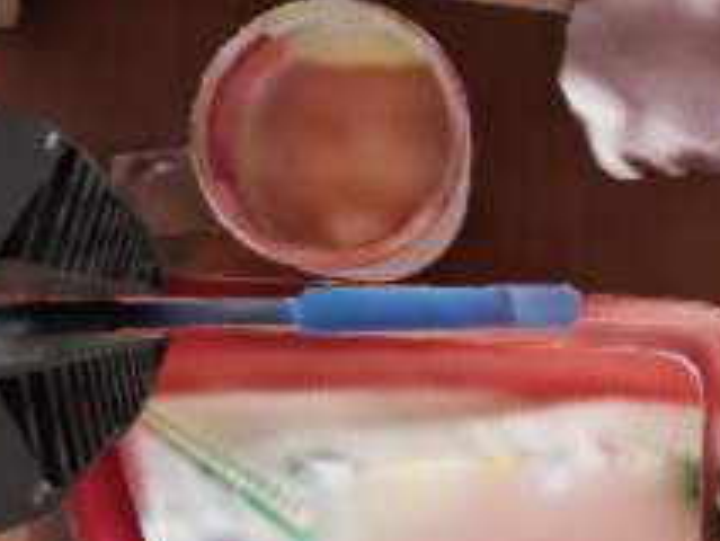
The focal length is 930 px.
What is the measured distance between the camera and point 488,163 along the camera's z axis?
1.081 ft

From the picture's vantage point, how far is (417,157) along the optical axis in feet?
0.719

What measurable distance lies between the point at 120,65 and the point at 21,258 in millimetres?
219

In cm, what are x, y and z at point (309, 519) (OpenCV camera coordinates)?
(-1.0, 5.7, 22.6)

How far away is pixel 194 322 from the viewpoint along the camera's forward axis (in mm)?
185

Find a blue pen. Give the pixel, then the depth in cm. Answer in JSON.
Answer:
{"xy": [349, 302], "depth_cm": 18.0}

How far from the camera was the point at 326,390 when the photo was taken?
22.7 centimetres

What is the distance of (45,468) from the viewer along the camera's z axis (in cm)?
15.4

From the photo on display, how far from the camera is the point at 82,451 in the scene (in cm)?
16.1

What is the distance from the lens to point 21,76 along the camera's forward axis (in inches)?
13.81

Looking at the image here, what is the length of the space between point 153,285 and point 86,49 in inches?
7.54

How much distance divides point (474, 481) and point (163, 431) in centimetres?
7.4

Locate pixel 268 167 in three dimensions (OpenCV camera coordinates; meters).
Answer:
(-0.020, -0.025, 0.223)

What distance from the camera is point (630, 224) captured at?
0.323 metres
